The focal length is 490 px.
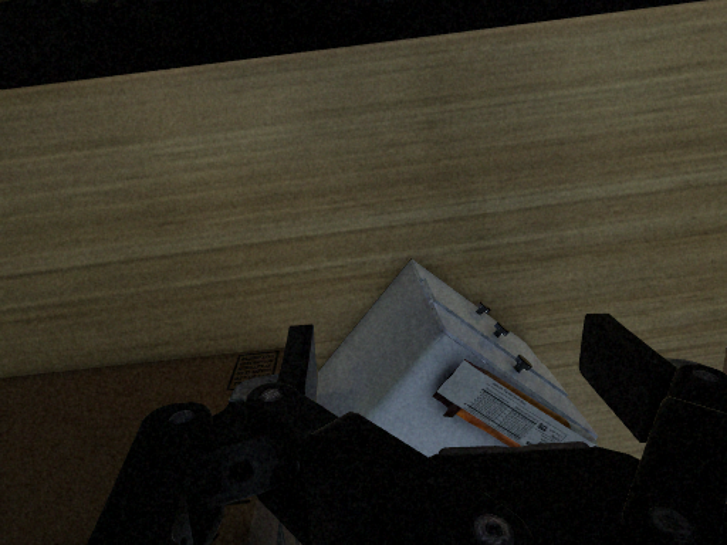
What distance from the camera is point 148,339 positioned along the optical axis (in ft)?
1.672

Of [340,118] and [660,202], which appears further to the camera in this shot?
[660,202]

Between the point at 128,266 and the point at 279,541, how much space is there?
0.953 ft

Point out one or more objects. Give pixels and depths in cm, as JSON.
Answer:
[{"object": "food packet", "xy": [489, 399], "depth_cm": 34.3}]

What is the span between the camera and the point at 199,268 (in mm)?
487

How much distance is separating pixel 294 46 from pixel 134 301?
0.876m

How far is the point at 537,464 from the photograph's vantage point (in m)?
0.090

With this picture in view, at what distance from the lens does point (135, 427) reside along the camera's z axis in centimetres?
40.8

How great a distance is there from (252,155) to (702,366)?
40.5cm

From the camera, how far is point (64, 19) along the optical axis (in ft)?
3.655

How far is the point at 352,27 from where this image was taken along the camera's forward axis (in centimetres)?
115.4

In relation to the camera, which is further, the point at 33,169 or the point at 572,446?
the point at 33,169

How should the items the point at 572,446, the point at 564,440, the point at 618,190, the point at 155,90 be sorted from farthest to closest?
the point at 618,190 > the point at 155,90 > the point at 564,440 > the point at 572,446

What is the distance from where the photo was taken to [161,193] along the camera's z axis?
46.0cm

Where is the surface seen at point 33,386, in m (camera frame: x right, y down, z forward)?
(-0.329, 0.114, 0.488)

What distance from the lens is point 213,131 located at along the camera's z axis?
444 mm

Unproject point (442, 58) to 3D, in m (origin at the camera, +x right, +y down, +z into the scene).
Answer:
(0.070, -0.189, 0.434)

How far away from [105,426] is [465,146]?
1.321 feet
